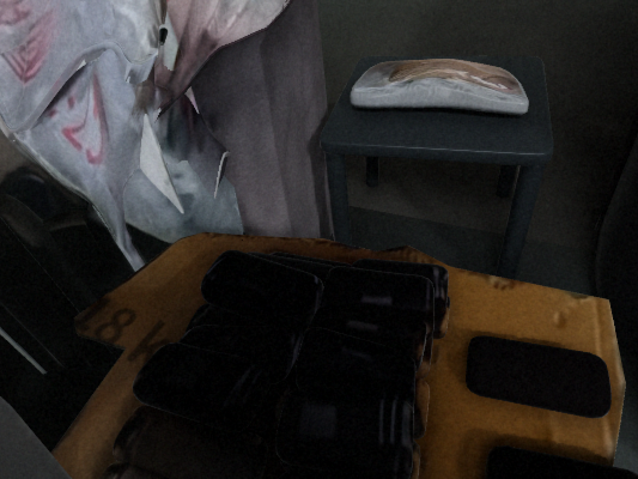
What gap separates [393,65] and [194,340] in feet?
1.849

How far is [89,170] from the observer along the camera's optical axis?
1.627 ft

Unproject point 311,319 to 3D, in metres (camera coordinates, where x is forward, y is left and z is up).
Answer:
(0.300, 0.005, -0.051)

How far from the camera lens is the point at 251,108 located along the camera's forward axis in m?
0.581

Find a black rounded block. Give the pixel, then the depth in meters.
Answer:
(223, 382), 0.264 meters

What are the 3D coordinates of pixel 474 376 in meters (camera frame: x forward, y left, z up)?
(0.286, -0.094, -0.083)

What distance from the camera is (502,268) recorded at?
0.723 metres

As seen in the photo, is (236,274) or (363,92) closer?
(236,274)

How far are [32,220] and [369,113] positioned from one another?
45.9 centimetres

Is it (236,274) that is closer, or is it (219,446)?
(219,446)

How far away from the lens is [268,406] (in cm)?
27.9

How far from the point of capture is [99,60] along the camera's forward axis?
41.7cm

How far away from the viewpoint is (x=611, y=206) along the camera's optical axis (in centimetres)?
74.5

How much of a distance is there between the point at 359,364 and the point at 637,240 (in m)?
0.500

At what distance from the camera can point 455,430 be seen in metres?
0.279

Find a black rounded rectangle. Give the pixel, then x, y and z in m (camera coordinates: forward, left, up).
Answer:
(509, 359), at (0.289, -0.116, -0.073)

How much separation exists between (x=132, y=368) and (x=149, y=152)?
261mm

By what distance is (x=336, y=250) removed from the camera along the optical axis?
0.397 metres

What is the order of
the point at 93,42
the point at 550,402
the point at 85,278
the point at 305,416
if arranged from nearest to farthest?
1. the point at 305,416
2. the point at 550,402
3. the point at 93,42
4. the point at 85,278
